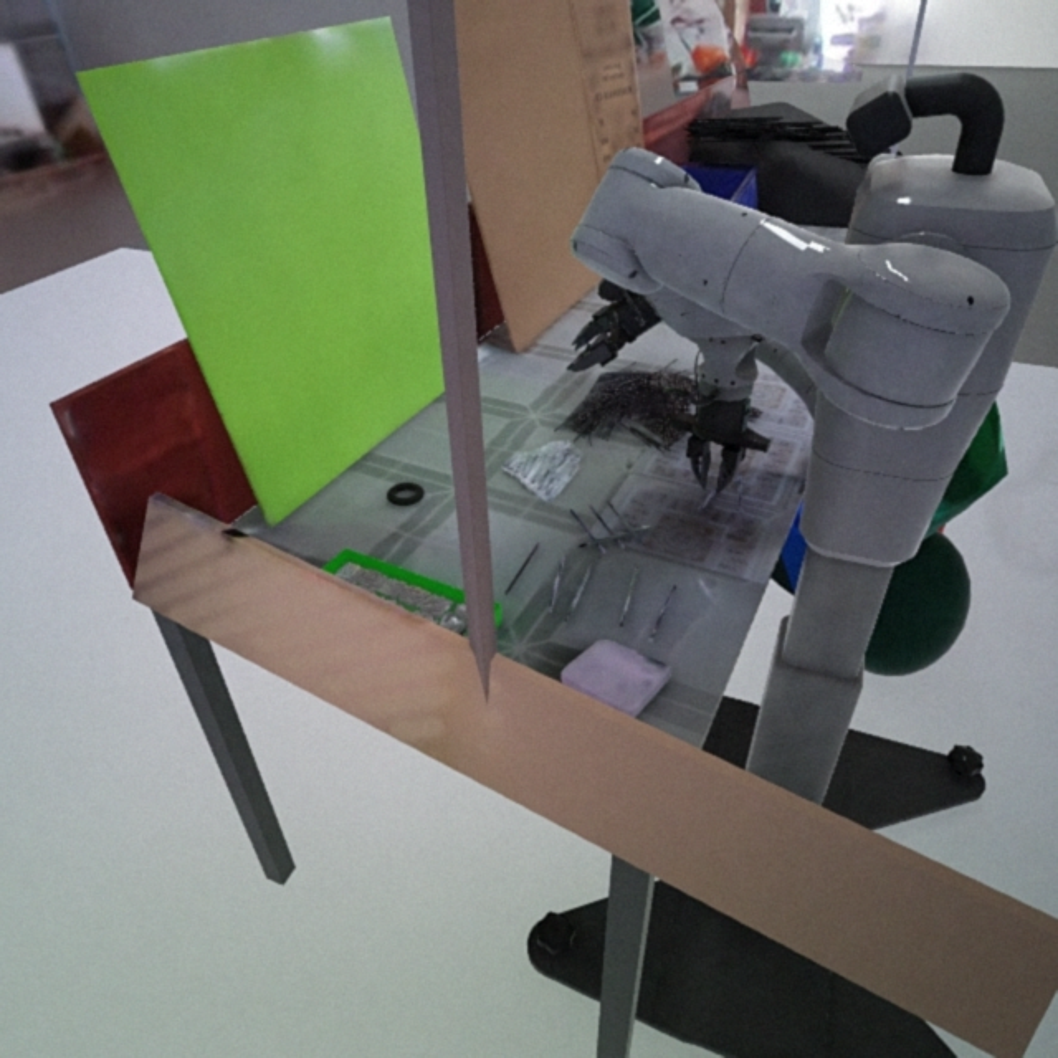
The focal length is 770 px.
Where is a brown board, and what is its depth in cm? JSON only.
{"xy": [913, 923], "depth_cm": 59.6}
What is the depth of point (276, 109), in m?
1.105
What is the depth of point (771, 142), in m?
2.568
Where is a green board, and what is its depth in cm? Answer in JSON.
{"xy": [283, 154], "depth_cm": 112.2}
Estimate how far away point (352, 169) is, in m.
1.245
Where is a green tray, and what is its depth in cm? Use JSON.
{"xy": [427, 584], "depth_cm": 102.2}
